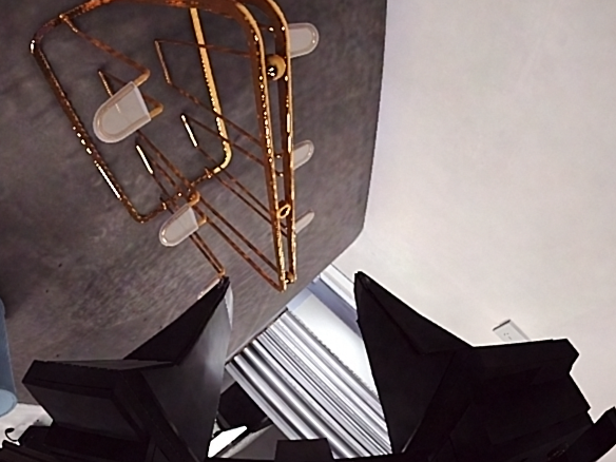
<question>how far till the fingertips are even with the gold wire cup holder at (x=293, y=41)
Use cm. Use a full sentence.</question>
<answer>The along-axis distance from the fingertips to the gold wire cup holder at (x=293, y=41) works out to 6.7 cm.</answer>
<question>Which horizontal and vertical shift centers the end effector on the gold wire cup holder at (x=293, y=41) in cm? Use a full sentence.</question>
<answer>Depth aside, aligning with the gold wire cup holder at (x=293, y=41) needs a move of 0.2 cm right and 10.2 cm up.</answer>
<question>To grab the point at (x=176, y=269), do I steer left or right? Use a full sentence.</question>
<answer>In this image, the point at (x=176, y=269) sits on the gripper's left.</answer>
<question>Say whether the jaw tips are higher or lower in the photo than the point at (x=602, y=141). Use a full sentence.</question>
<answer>In the photo, the jaw tips appear lower than the point at (x=602, y=141).</answer>
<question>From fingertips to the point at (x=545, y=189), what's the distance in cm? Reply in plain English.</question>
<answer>Straight-line range from the fingertips to the point at (x=545, y=189): 44.3 cm.</answer>
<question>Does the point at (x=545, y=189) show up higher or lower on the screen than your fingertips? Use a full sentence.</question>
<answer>The point at (x=545, y=189) is higher in the photo.</answer>
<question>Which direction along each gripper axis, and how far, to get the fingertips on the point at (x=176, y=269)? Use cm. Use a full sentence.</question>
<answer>The fingertips will meet the point at (x=176, y=269) after a gripper-frame move of 15.1 cm left, 15.5 cm down and 26.4 cm forward.</answer>
